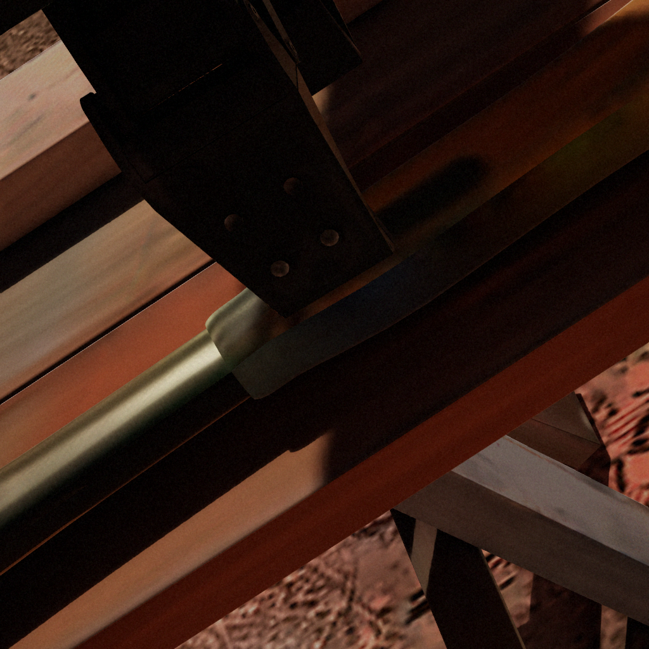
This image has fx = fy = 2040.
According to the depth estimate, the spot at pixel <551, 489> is 45.9 inches from the camera.
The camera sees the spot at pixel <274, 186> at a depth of 15.0 inches.
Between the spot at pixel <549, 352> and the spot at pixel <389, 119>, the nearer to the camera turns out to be the spot at pixel <549, 352>.
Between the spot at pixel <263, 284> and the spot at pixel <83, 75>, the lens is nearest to the spot at pixel <263, 284>.
